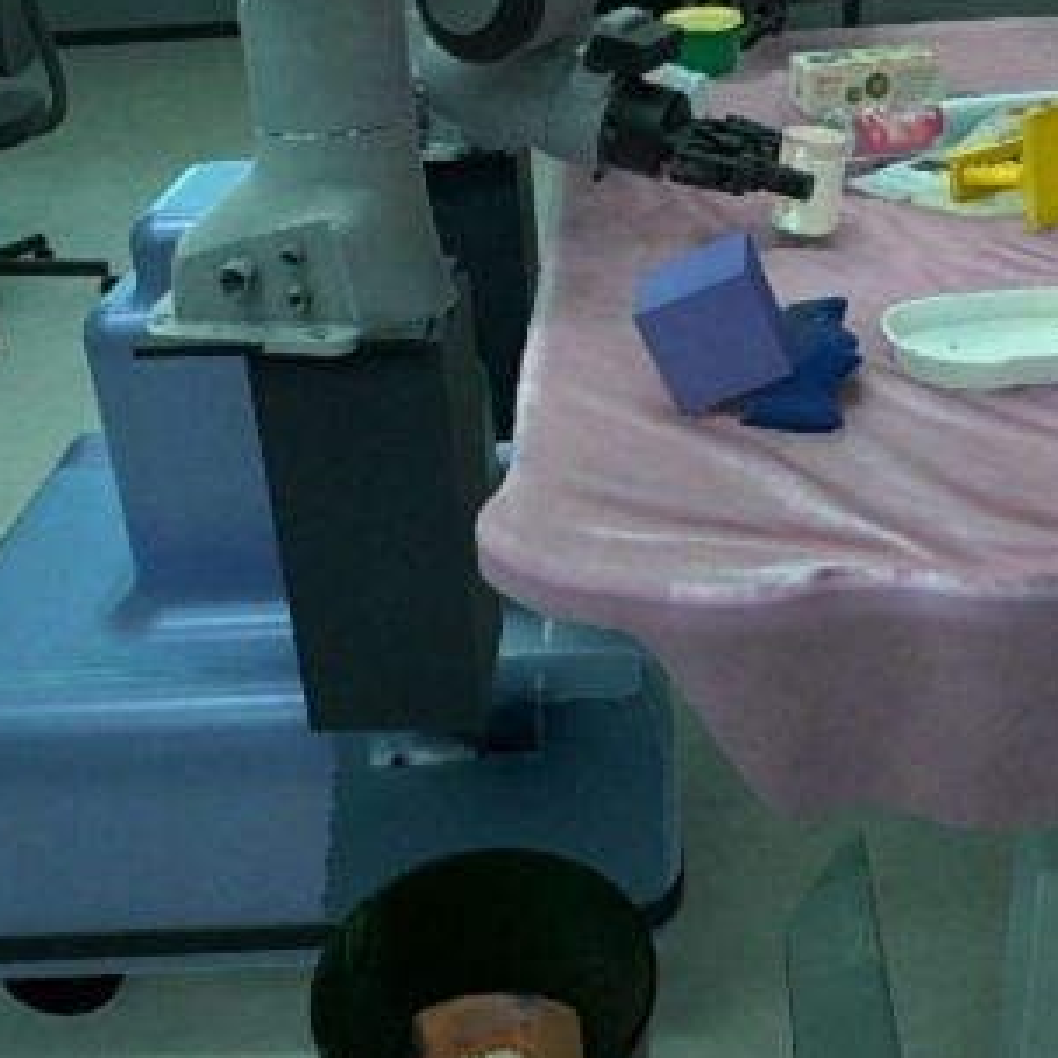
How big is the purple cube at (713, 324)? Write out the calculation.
Physical size: about 8.2 cm
Edge pixels: (649, 351), (774, 299)
Size in pixels = sqrt((774 - 649)^2 + (351 - 299)^2) = 135 px
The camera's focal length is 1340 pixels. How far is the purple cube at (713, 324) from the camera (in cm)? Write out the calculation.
Depth = focal length * physical size / size in pixels = 1340 * 8.2 / 135 = 81.4 cm
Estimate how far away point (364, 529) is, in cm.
98.8
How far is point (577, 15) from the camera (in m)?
1.078
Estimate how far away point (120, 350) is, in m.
1.151
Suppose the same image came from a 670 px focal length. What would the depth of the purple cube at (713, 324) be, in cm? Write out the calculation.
Depth = focal length * physical size / size in pixels = 670 * 8.2 / 135 = 40.7 cm
